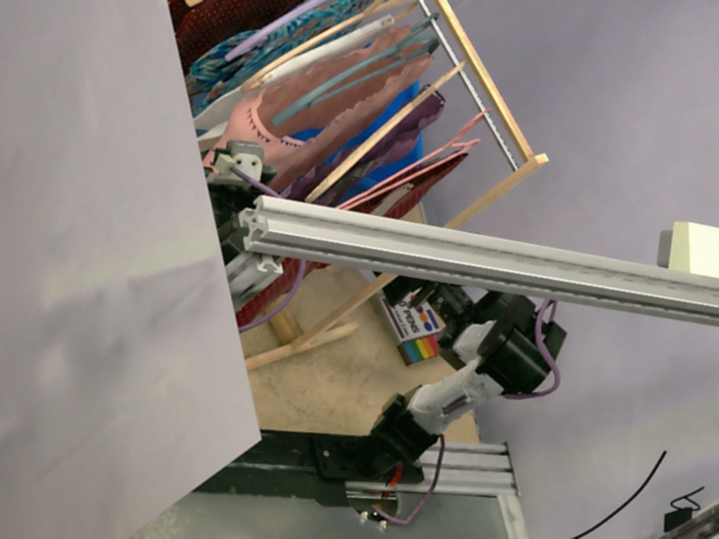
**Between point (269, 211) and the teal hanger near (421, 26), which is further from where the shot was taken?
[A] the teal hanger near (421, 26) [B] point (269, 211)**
A

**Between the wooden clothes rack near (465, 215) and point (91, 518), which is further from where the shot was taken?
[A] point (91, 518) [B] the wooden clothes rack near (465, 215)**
B

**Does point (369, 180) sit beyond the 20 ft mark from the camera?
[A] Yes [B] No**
B

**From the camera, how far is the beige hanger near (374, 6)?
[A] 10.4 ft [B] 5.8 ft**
A

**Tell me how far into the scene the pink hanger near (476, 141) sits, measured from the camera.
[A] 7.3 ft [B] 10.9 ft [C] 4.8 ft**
B

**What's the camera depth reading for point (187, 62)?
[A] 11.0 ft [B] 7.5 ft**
A

